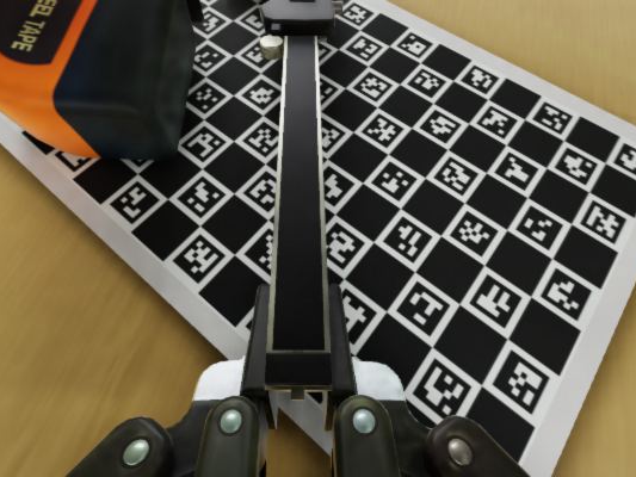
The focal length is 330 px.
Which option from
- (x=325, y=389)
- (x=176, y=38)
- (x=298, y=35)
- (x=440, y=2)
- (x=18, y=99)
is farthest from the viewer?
(x=440, y=2)

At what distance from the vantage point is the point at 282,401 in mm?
111

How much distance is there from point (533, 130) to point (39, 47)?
0.211 metres

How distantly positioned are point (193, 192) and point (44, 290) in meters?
0.071

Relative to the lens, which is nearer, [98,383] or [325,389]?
[325,389]

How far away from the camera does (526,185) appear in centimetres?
15.1

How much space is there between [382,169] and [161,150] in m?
0.097

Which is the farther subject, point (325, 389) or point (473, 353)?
point (473, 353)

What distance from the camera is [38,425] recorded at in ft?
0.358

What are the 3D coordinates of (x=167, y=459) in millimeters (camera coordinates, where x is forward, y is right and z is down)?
(65, -30, 45)

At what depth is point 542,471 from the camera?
10.8cm

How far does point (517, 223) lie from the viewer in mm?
143

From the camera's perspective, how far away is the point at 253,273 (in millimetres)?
128

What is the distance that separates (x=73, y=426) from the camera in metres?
0.110

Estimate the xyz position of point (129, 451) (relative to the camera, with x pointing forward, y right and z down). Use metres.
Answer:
(0.063, -0.038, 0.042)

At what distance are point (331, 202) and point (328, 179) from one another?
0.038 feet

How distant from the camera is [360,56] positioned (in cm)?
17.8
